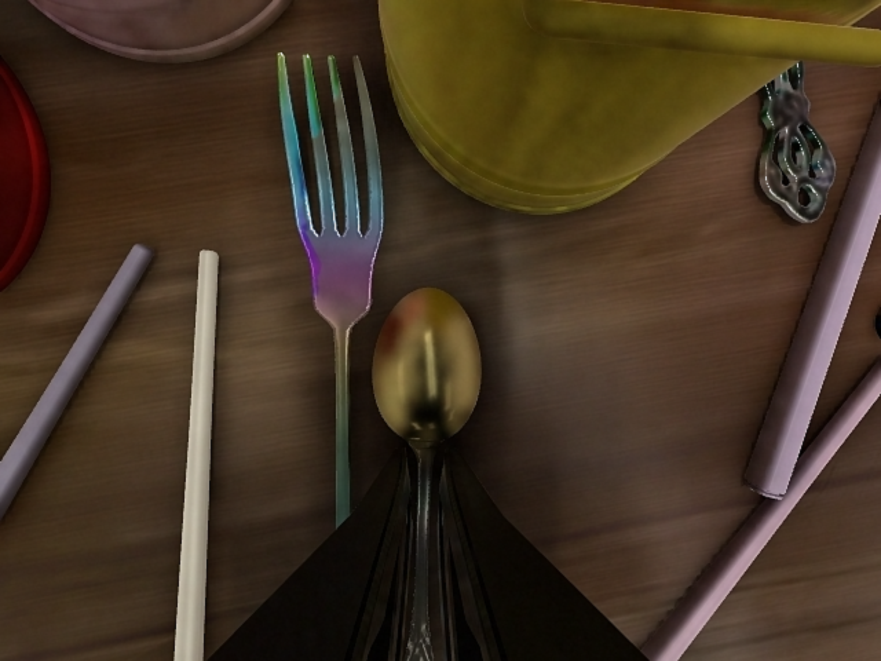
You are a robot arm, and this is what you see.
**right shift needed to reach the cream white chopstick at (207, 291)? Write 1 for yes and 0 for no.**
0

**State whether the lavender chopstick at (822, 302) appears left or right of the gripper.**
Right.

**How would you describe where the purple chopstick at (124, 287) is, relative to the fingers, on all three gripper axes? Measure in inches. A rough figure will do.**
Travel 3 in left, 2 in up and 1 in forward.

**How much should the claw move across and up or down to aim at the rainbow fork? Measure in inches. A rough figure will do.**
Move 1 in left and 2 in up to align with the rainbow fork.

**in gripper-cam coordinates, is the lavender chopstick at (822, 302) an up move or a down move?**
That's a move up.

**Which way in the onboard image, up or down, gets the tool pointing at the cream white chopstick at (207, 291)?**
Direction: up.

